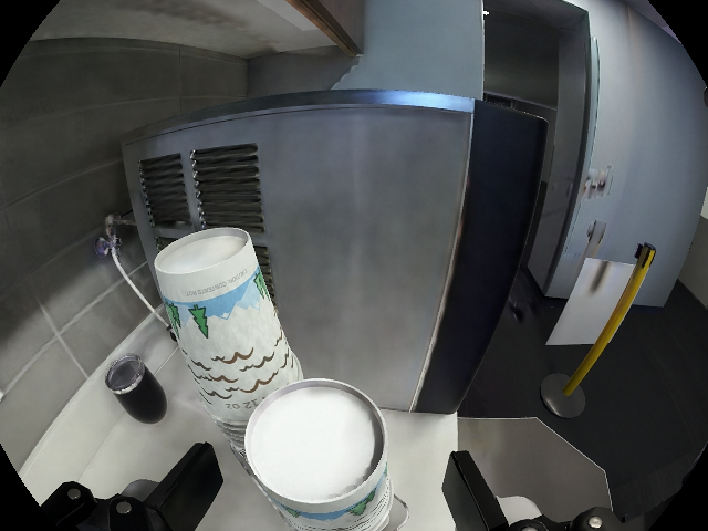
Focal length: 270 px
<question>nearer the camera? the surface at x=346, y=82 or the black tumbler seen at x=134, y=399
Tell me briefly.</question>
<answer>It's the black tumbler seen at x=134, y=399.</answer>
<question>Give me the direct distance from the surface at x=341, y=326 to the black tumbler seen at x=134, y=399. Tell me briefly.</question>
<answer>Just about 0.353 metres.</answer>
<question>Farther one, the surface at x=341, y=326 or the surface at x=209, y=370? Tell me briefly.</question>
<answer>The surface at x=341, y=326 is the farther one.</answer>
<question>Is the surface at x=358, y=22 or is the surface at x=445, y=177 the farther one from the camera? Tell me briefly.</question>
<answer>The surface at x=358, y=22.</answer>
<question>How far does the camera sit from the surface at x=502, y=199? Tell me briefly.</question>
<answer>It's 0.222 metres away.</answer>
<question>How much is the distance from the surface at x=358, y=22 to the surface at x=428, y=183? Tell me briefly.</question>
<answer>Somewhere around 0.530 metres.</answer>
